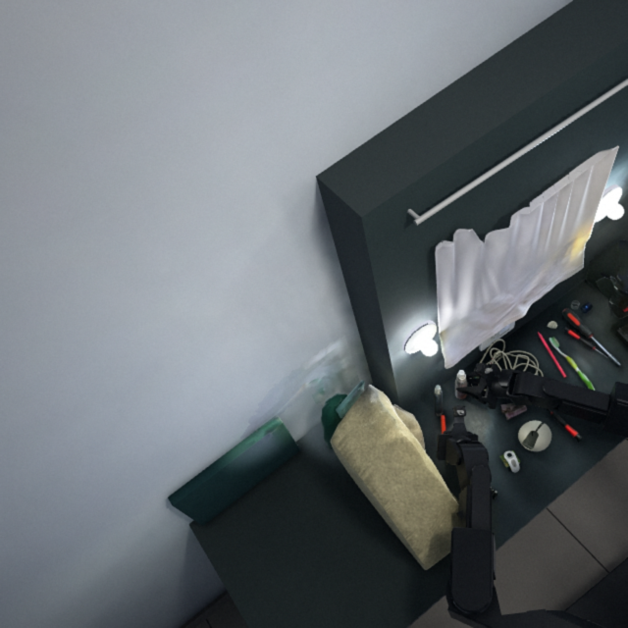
> What's the distance from my viewpoint to the white hanging cloth at (505, 280)? Tell me briefly.
I'd estimate 1.42 metres.
> Let me know the depth of the spot at pixel (455, 134). Tell me briefly.
Maybe 1.07 metres.
> Does the gap between the lens and the large beige fuzzy block at (388, 478) exceed 3.4 metres?
No.
> How much extra depth does the white egg-shaped shell at (526, 435) have over the spot at pixel (518, 54)? Tell me briefly.
Something like 0.43 metres.
> Estimate, in the real 3D scene, the distance from the large beige fuzzy block at (388, 478) to the white hanging cloth at (505, 280). Tell me briefly.
Roughly 0.52 metres in a straight line.
> Would the spot at pixel (521, 245) be farther from the viewpoint than the spot at pixel (468, 179)?
Yes.
> What distance separates the white lamp at (422, 337) from the camera? Tell me briefly.
About 1.43 metres from the camera.
> Does the spot at pixel (590, 551) appear closer to the camera than the spot at pixel (178, 492) in this picture?
No.
